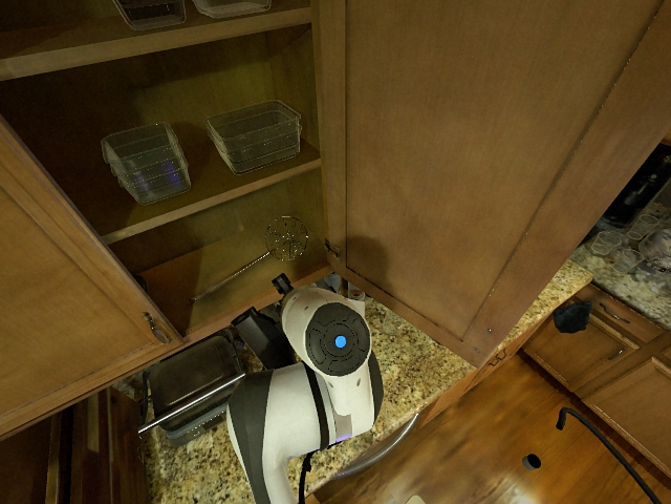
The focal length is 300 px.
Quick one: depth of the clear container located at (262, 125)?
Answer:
Maybe 71.0 centimeters.
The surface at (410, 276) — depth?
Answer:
Approximately 65.4 centimeters.
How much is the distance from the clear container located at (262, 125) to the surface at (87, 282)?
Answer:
Looks like 48.2 centimeters.
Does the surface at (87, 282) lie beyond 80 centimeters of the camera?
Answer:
No.
